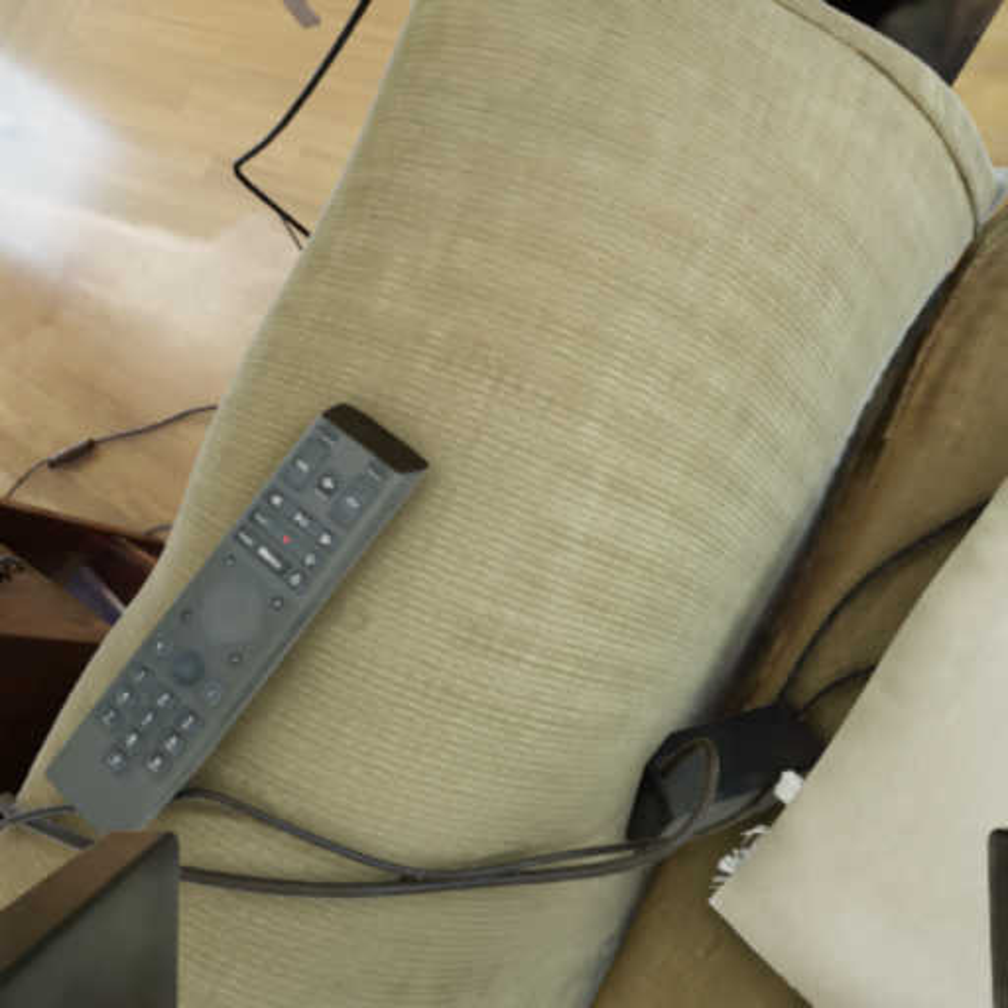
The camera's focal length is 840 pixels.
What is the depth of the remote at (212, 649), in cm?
30.7
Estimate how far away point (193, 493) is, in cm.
39.9
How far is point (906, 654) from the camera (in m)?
0.387
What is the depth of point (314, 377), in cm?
35.1
